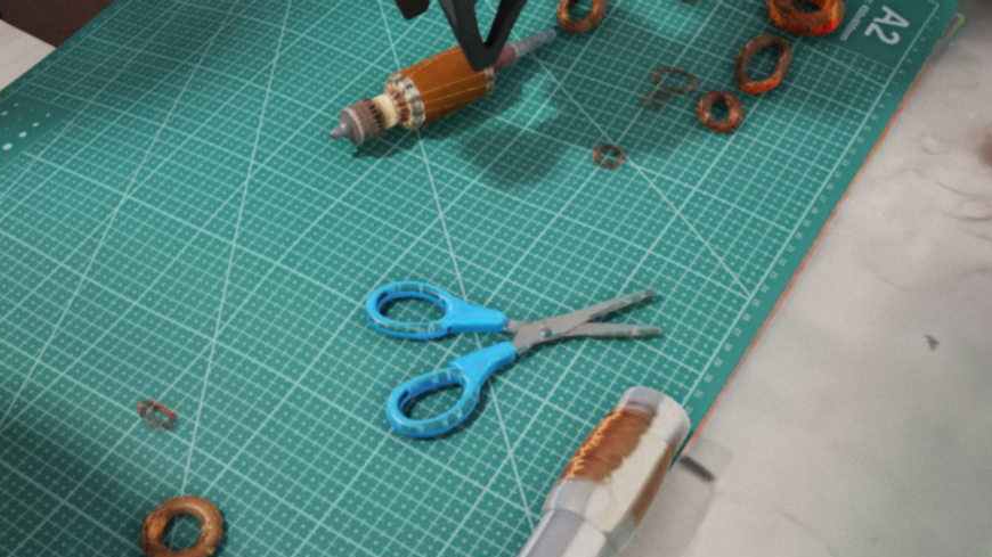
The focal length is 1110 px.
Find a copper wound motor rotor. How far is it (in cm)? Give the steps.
Position in the image: (429, 83)
Endpoints: (429, 58), (456, 110)
Apparent size = sqrt((456 - 429)^2 + (110 - 58)^2) = 59 px
Actual size ≈ 3.2 cm
Distance from the camera = focal length * actual size / apparent size = 1110 * 3.2 / 59 = 60.2 cm
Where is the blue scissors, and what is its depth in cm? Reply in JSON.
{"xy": [563, 326], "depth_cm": 52.4}
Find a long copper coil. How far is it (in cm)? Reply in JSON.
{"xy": [751, 49], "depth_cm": 63.1}
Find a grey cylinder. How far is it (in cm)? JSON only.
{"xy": [623, 458], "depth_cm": 44.6}
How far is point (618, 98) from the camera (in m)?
0.624
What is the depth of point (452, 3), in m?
0.516
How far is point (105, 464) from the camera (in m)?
0.506
